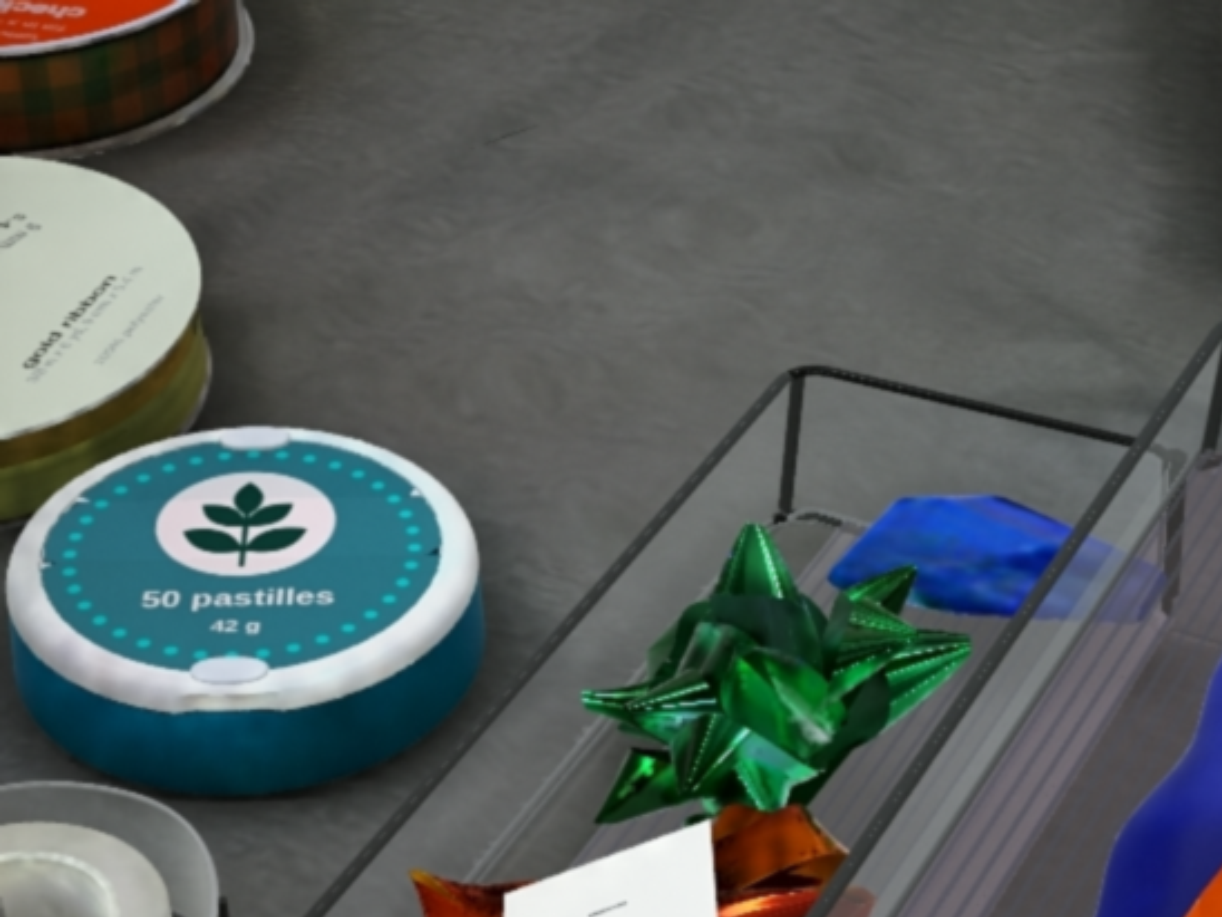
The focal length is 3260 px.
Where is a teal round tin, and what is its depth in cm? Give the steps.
Pixel: (199, 619)
Opposite edges: (11, 632), (481, 589)
Span in the image = sqrt((481 - 11)**2 + (632 - 589)**2) = 472 px
Actual span ~ 7.6 cm
Depth = focal length * actual span / span in the image = 3260 * 7.6 / 472 = 52.5 cm
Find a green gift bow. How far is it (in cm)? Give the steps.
Pixel: (736, 710)
Opposite edges: (605, 822), (873, 575)
Span in the image = sqrt((873 - 605)**2 + (822 - 575)**2) = 364 px
Actual span ~ 5.7 cm
Depth = focal length * actual span / span in the image = 3260 * 5.7 / 364 = 51.0 cm
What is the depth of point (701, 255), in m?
0.671
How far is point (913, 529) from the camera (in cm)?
56.5
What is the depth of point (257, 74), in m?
0.721
